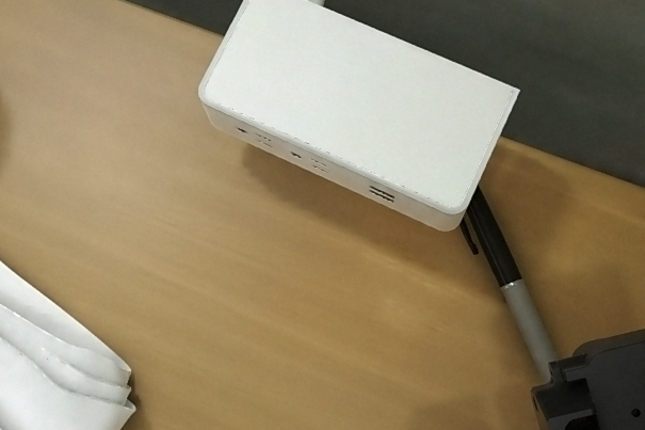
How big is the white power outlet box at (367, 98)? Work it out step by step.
True size ≈ 14.0 cm
Edges: (226, 33), (491, 155)
Apparent size = √((491 − 226)² + (155 − 33)²) = 292 px
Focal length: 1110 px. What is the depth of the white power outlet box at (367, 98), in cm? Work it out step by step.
Depth = focal length × true size ÷ apparent size = 1110 × 14.0 ÷ 292 = 53.2 cm
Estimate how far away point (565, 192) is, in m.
0.586
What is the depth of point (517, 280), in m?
0.564
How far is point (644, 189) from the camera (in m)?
0.582
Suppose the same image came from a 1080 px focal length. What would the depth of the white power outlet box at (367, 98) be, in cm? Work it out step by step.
Depth = focal length × true size ÷ apparent size = 1080 × 14.0 ÷ 292 = 51.8 cm
